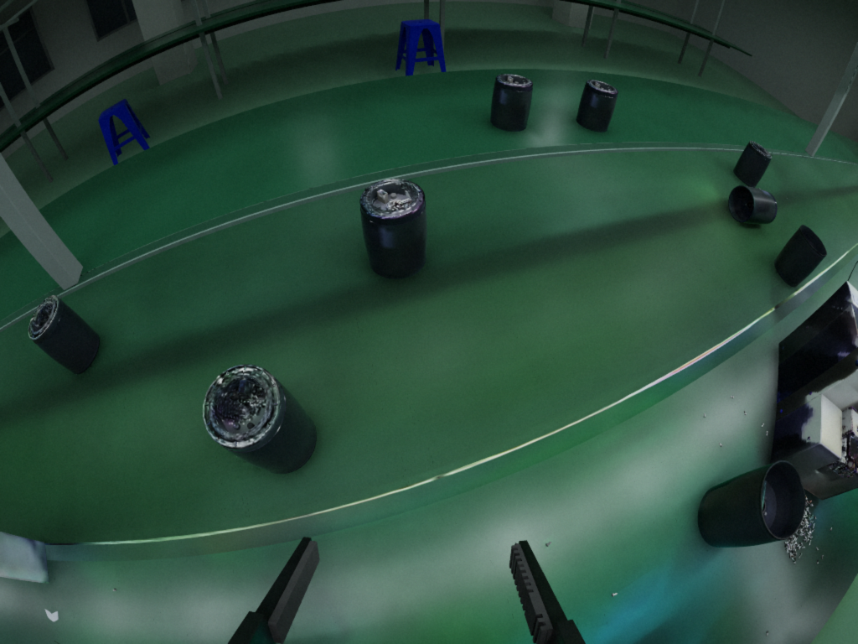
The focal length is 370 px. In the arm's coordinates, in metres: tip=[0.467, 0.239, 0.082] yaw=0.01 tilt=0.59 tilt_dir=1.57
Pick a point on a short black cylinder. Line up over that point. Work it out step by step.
Short black cylinder: at (405, 254)
Where the gripper would land: (420, 545)
Error right in the image ≈ -0.017 m
Error up in the image ≈ 0.276 m
Image right, in the arm's axes = (cos(yaw), sin(yaw)) = (cos(0.01), sin(0.01)) = (1.000, 0.010)
Image up, in the arm's axes = (-sin(yaw), cos(yaw)) = (-0.010, 1.000)
Move = error right × image right + error up × image up = -0.017 × (1.000, 0.010) + 0.276 × (-0.010, 1.000) = (-0.020, 0.276) m
Target = tip + move = (0.467, 0.239) + (-0.020, 0.276) = (0.447, 0.515) m
Distance to move = √((-0.020)² + 0.276²) = 0.277 m
Lined up before the move (within 0.02 m)? 0.277 ≥ 0.02, so no
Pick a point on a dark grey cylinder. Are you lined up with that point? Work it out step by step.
Dark grey cylinder: at (258, 426)
Where the gripper would land: (420, 545)
Error right in the image ≈ -0.110 m
Error up in the image ≈ 0.074 m
Image right, in the arm's axes = (cos(yaw), sin(yaw)) = (cos(0.01), sin(0.01)) = (1.000, 0.010)
Image up, in the arm's axes = (-sin(yaw), cos(yaw)) = (-0.010, 1.000)
Move = error right × image right + error up × image up = -0.110 × (1.000, 0.010) + 0.074 × (-0.010, 1.000) = (-0.111, 0.073) m
Target = tip + move = (0.467, 0.239) + (-0.111, 0.073) = (0.356, 0.312) m
Distance to move = √((-0.111)² + 0.073²) = 0.133 m
Lined up (within 0.02 m)? 0.133 ≥ 0.02, so no
